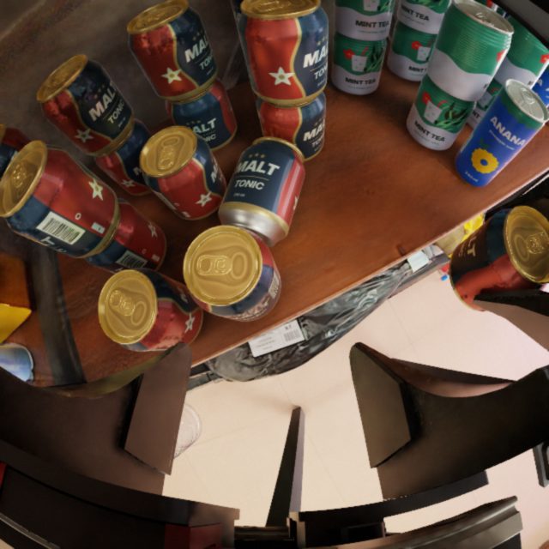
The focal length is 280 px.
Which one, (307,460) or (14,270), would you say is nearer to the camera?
(14,270)

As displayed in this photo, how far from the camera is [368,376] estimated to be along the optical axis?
4.42 inches

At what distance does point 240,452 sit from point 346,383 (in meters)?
0.591

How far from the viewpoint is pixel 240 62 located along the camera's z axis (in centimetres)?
30.6

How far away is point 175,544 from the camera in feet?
0.060

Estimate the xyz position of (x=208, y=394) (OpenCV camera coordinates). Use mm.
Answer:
(-309, 557, 1218)

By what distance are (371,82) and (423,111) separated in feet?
0.293

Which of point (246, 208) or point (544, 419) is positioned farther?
point (246, 208)

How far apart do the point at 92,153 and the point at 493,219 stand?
0.330 meters

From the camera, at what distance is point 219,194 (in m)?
0.265

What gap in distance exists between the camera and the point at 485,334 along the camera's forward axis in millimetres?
1122

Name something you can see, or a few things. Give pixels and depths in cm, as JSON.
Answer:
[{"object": "green white can", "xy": [475, 47], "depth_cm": 13.6}, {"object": "red blue can", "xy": [270, 203], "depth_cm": 22.1}]

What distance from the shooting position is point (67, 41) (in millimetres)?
177

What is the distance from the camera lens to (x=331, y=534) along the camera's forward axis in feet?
0.219

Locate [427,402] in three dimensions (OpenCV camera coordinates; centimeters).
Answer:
(4.4, 3.6, 6.7)

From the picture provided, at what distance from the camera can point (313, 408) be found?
1155 mm

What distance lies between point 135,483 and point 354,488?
1.412 metres

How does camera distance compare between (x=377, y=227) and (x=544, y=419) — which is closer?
(x=544, y=419)
